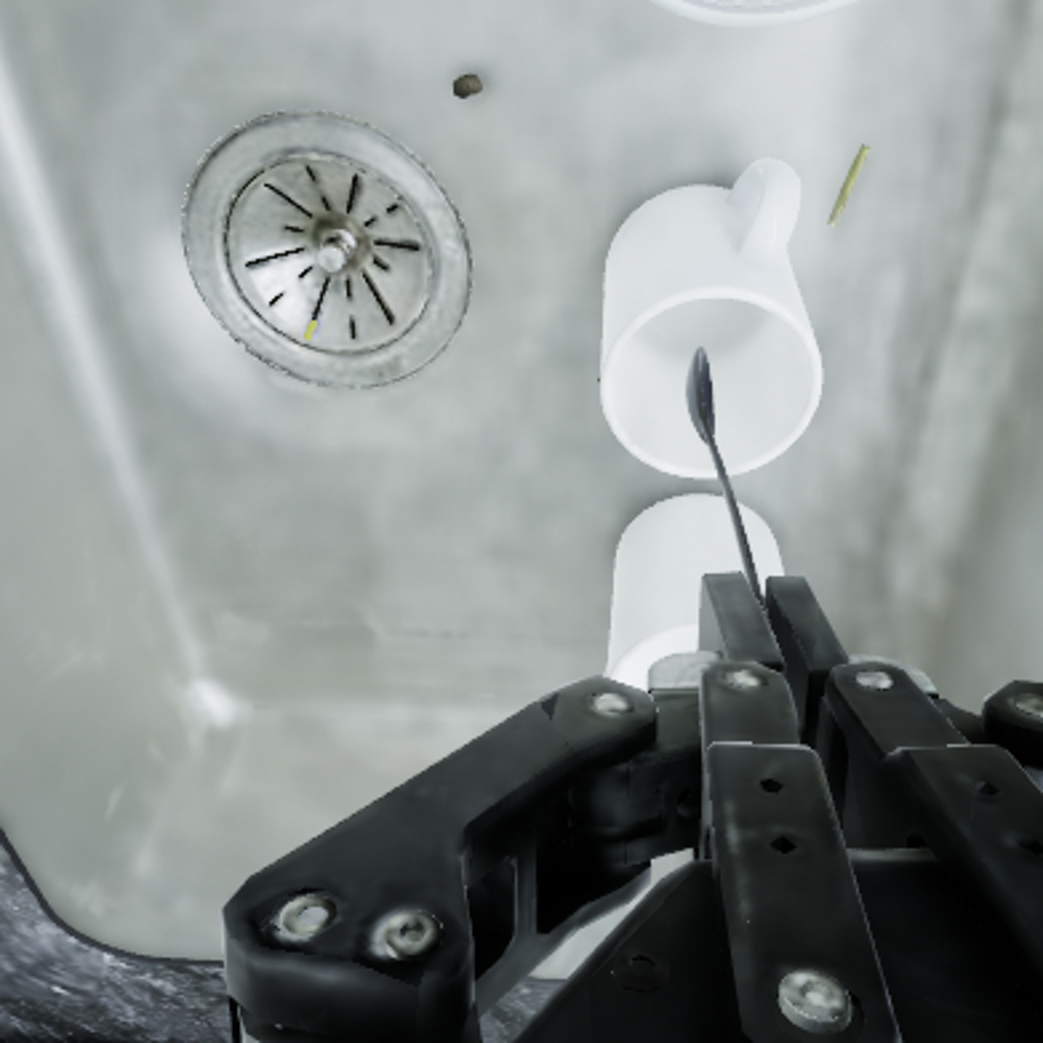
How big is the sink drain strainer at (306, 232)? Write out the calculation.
Actual size: about 8.2 cm
Opposite edges: (252, 178), (405, 331)
Size in pixels = sqrt((405 - 252)^2 + (331 - 178)^2) = 216 px
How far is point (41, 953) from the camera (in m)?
0.428
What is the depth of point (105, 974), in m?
0.436
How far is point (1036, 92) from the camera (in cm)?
31.4
